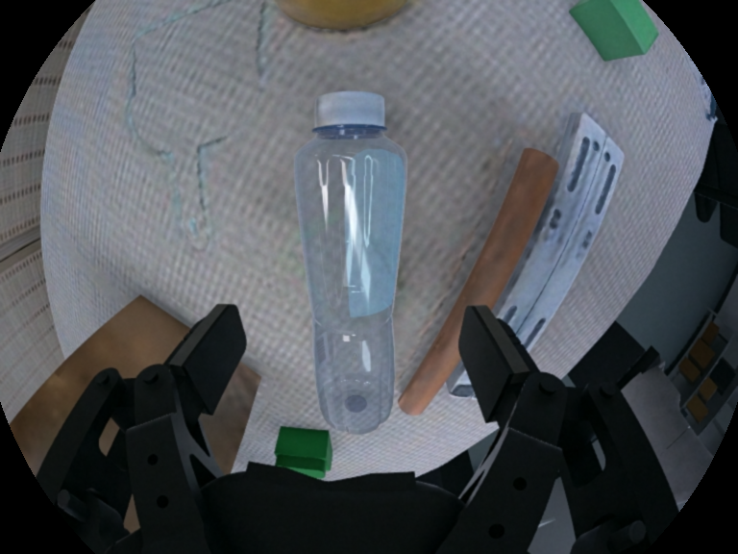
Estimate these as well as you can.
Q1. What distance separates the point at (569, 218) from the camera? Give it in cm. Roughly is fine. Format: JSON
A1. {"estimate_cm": 16}

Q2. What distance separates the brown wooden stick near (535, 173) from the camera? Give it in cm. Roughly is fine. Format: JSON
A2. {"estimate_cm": 14}

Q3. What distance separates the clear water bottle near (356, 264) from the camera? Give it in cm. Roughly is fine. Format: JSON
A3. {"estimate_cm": 13}

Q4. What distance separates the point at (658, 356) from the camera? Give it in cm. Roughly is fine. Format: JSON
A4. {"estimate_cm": 24}

